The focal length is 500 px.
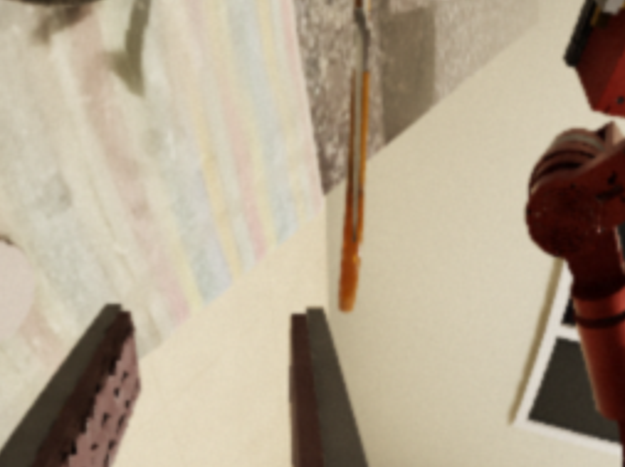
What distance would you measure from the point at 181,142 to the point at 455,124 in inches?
63.59

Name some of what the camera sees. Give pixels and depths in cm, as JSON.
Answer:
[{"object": "orange handled scissors", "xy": [354, 250], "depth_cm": 12.4}]

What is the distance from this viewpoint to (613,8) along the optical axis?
0.476ft

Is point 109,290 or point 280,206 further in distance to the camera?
point 280,206

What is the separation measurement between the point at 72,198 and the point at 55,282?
0.026 meters

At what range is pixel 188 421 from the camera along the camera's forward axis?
158.0 centimetres

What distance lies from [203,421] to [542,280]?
52.84 inches

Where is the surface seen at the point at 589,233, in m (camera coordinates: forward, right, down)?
(0.311, 0.194, 0.001)

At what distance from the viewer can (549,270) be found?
5.585 ft

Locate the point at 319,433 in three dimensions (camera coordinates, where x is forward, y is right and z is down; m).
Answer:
(0.062, 0.001, 0.026)

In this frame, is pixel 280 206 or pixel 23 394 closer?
pixel 23 394

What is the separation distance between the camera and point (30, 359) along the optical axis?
0.133 meters

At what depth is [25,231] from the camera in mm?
124

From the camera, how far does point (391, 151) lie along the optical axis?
1.831 m

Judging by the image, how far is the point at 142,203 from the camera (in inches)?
6.44

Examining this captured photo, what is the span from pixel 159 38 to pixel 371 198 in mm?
1845

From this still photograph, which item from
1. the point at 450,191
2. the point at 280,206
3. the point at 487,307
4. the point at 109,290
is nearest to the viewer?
the point at 109,290

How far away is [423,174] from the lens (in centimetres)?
180.5
